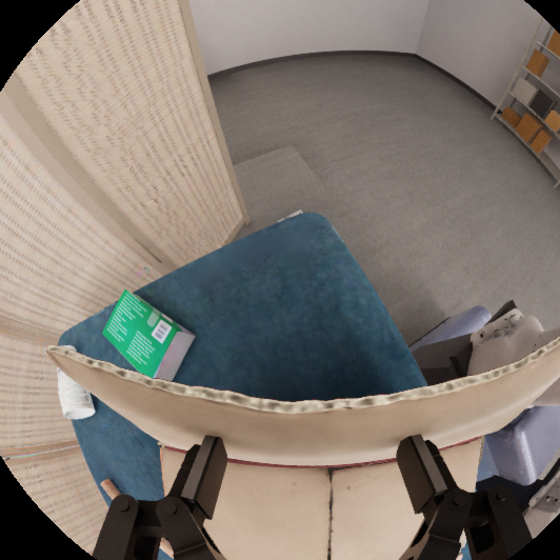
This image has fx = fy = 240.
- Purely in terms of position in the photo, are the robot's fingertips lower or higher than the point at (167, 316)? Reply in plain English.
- The robot's fingertips are lower in the photo.
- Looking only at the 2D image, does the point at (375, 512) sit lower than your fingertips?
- Yes.
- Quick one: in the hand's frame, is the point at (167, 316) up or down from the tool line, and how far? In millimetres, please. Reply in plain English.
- The TCP, moving up or down in gripper coordinates to center on the point at (167, 316), needs to go 54 millimetres down.
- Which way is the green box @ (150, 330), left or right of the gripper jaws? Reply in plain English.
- Horizontally, the green box @ (150, 330) is offset from the gripper to the left.
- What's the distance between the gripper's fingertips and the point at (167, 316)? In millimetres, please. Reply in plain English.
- Measured from the fingertips, the point at (167, 316) is 377 millimetres away.
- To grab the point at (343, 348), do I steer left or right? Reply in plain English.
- Relative to my fingers, the point at (343, 348) is on my right.
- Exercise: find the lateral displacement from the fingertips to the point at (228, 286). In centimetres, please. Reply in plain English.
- With respect to the gripper tips, the lateral displacement of the point at (228, 286) is 13.2 centimetres left.
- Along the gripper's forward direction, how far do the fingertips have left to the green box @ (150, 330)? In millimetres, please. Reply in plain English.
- For the fingertips to be even with the green box @ (150, 330), the arm must advance 225 millimetres.
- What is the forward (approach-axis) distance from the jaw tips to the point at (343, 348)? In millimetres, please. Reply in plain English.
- The approach-axis offset between the TCP and the point at (343, 348) is 256 millimetres.
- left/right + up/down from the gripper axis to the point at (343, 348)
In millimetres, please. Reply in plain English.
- The sideways and vertical offset from the gripper's axis to the point at (343, 348) is 60 millimetres right and 92 millimetres down.
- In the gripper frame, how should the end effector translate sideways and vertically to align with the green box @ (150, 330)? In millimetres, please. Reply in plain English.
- To line the gripper up with the green box @ (150, 330) in its own frame, it should move 249 millimetres left and 56 millimetres down.
